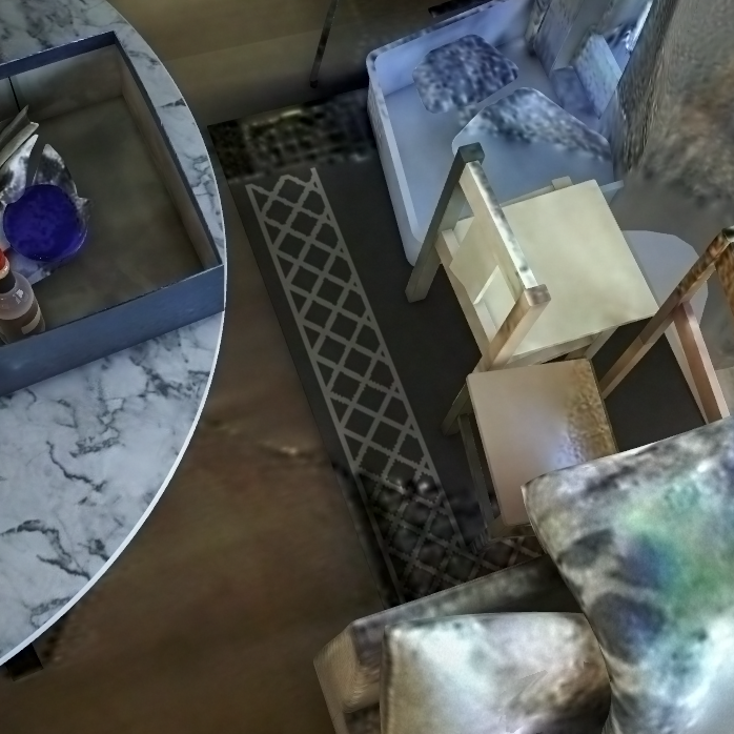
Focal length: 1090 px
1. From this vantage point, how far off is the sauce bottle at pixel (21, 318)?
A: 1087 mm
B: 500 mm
A: 1087 mm
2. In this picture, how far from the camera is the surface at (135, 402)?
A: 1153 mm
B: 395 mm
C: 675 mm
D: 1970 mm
A: 1153 mm
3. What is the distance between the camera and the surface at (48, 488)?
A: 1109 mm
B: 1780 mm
A: 1109 mm
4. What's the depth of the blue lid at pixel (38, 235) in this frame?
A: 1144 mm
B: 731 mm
A: 1144 mm
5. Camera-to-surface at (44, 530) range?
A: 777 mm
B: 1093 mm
B: 1093 mm
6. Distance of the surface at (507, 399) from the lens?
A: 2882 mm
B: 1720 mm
B: 1720 mm
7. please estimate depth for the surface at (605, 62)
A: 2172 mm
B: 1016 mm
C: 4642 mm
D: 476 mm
A: 2172 mm
